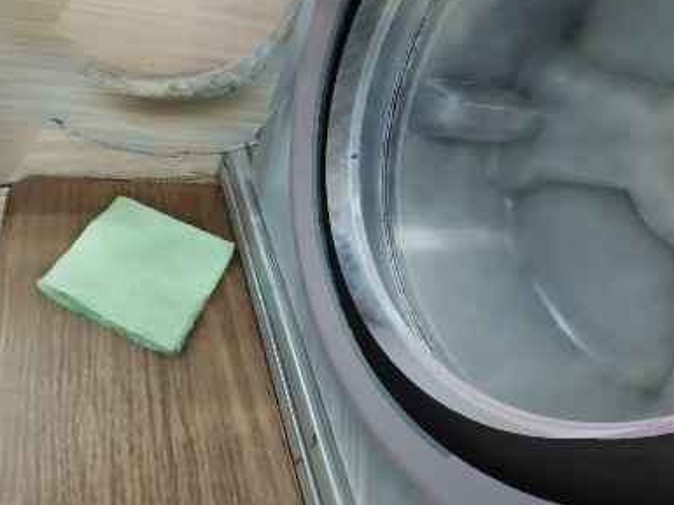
greater camera distance (pixel (7, 462), the green cloth @ (153, 270)): the green cloth @ (153, 270)
foreground pick, pixel (30, 490) vs pixel (459, 497): pixel (459, 497)
pixel (266, 130) camera distance: 328 millimetres
less depth (pixel (67, 213) vs pixel (380, 353)): pixel (380, 353)
the green cloth @ (153, 270) ↔ pixel (67, 213) distance: 84 millimetres
